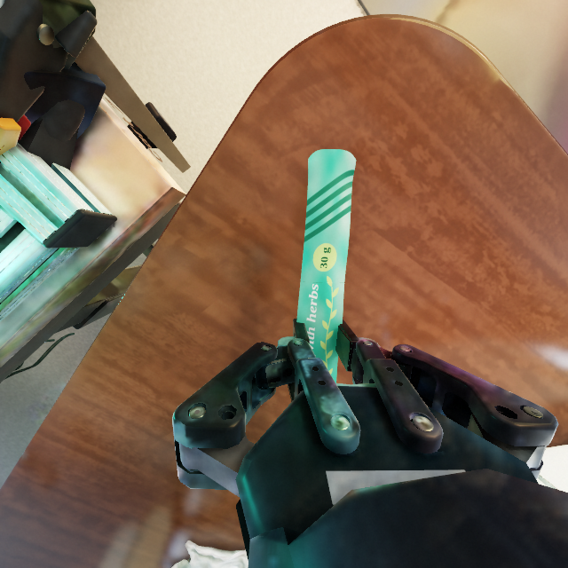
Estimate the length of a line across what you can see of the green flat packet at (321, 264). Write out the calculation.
True span ≈ 3.0 cm
Edge pixels: (302, 263), (345, 266)
Apparent span = sqrt((345 - 302)^2 + (266 - 263)^2) = 43 px
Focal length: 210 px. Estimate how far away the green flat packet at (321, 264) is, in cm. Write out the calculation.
Depth = focal length * true span / apparent span = 210 * 3.0 / 43 = 14.7 cm
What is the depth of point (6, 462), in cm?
109.9
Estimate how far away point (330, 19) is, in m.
0.78
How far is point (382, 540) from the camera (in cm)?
2.9
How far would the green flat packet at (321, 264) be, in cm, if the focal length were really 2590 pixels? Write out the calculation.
Depth = focal length * true span / apparent span = 2590 * 3.0 / 43 = 180.7 cm
